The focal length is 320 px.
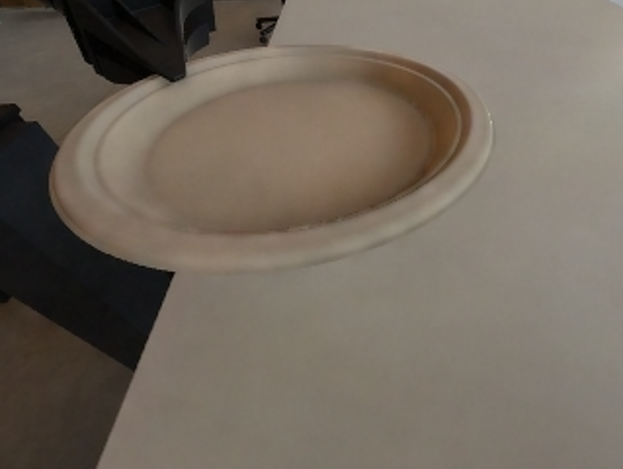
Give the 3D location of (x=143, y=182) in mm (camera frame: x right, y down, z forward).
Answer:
(-81, -29, 176)

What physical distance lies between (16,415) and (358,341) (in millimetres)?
1211

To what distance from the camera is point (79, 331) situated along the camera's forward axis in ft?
2.56

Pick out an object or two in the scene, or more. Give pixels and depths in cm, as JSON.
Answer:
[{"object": "light brown plate", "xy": [278, 157], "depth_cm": 17.9}]

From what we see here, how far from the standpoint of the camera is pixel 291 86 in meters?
0.24

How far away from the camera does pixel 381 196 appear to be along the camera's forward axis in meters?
0.15

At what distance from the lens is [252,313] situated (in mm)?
275

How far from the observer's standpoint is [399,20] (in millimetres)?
659

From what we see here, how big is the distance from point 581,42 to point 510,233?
53.0cm

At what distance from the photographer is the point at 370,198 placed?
148mm

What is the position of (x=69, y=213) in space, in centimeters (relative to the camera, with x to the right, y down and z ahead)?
(-8.8, -1.0, 13.8)

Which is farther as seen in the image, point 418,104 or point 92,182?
point 418,104

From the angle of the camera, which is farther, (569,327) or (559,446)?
(569,327)

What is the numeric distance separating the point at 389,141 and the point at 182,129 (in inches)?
5.10

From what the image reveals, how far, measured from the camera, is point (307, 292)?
278 mm

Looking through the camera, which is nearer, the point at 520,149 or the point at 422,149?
the point at 422,149

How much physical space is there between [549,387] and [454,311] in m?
0.07

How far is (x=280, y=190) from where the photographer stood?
160 mm
